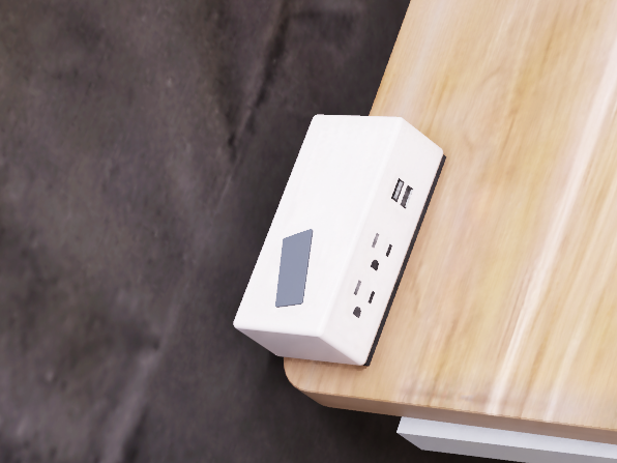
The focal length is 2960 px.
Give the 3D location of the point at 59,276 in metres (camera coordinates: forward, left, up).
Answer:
(1.664, 0.140, -0.025)

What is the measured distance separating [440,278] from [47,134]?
0.237 metres

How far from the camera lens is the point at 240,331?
1.767 metres

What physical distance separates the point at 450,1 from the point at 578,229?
21.1 cm

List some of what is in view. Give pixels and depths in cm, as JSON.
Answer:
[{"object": "white power strip", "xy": [313, 299], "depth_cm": 167.0}]

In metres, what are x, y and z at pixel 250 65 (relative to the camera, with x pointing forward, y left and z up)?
(1.755, 0.035, 0.098)

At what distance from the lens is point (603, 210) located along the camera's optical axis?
1631 millimetres

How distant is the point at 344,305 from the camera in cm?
166.7

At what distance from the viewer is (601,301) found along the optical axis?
1.601m

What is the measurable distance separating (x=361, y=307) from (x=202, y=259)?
11.5 centimetres

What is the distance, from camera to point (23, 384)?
5.424 ft

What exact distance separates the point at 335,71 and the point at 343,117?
90 mm

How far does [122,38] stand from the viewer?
5.516ft

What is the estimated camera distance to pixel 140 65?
1.693 metres

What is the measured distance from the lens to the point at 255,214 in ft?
5.801
